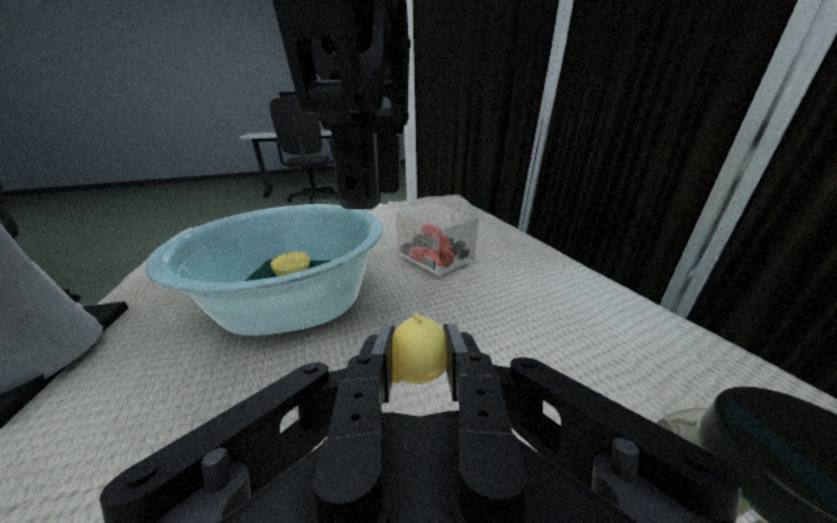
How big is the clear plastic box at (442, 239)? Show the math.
Physical size: about 13.0 cm
Edges: (397, 234), (475, 243)
Size in pixels = sqrt((475 - 397)^2 + (243 - 234)^2) = 79 px
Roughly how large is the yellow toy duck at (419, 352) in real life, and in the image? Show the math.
Physical size: about 3.3 cm
Edges: (419, 315), (419, 384)
Size in pixels = 384 - 315 = 69 px
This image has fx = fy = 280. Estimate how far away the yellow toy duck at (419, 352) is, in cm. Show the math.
Depth = focal length * physical size / size in pixels = 280 * 3.3 / 69 = 13.4 cm
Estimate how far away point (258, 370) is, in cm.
28.4
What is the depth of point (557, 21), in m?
0.735
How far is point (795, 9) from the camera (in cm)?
37.1
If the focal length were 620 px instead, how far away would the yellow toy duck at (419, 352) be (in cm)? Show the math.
Depth = focal length * physical size / size in pixels = 620 * 3.3 / 69 = 29.7 cm
